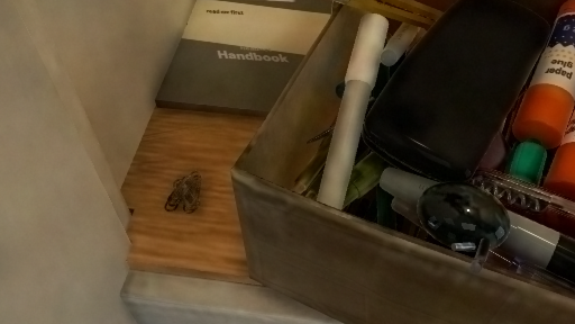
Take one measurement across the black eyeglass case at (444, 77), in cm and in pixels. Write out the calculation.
Actual size ≈ 6.2 cm
Edge pixels: (406, 56), (507, 113)
Size in pixels = √((507 − 406)² + (113 − 56)²) = 116 px
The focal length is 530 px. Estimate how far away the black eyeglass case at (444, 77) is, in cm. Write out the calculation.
Distance from the camera = focal length × actual size ÷ size in pixels = 530 × 6.2 ÷ 116 = 28.3 cm
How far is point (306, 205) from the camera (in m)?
0.212
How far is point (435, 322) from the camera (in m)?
0.235
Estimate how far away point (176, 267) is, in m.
0.309
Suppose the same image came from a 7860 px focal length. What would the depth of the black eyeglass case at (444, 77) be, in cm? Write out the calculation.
Distance from the camera = focal length × actual size ÷ size in pixels = 7860 × 6.2 ÷ 116 = 420.1 cm
